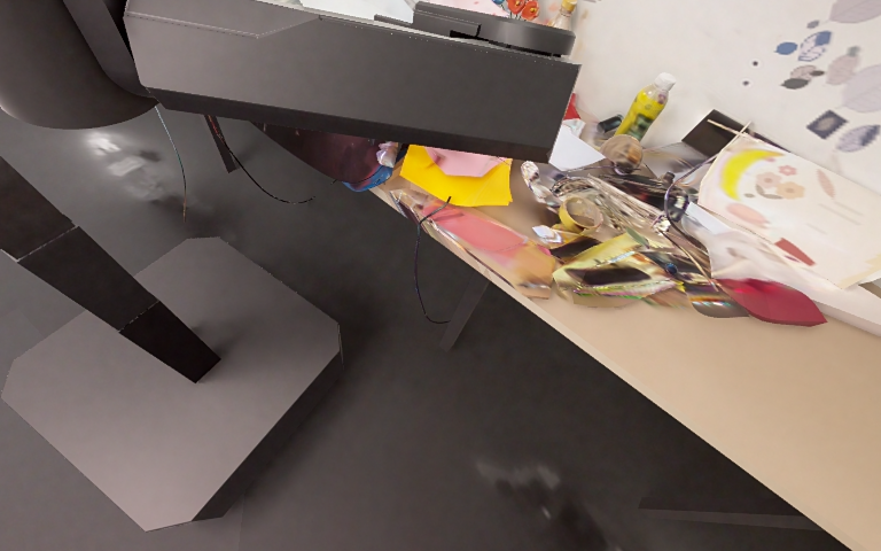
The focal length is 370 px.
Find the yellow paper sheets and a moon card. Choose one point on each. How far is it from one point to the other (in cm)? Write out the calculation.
Yellow paper sheets: at (421, 164), depth ≈ 71.3 cm
Moon card: at (761, 171), depth ≈ 78.3 cm
Gap across the image ≈ 71.6 cm
Depth gap = 78.3 - 71.3 = 7.0 cm
Straight-line distance = √(gap across the image² + depth gap²) = √(71.6² + 7.0²) = 71.9 cm
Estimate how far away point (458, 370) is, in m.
1.340
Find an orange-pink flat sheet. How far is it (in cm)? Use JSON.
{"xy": [535, 266], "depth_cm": 68.3}
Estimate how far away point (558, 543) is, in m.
1.120
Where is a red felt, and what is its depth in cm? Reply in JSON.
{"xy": [762, 304], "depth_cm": 71.5}
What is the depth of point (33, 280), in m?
1.243
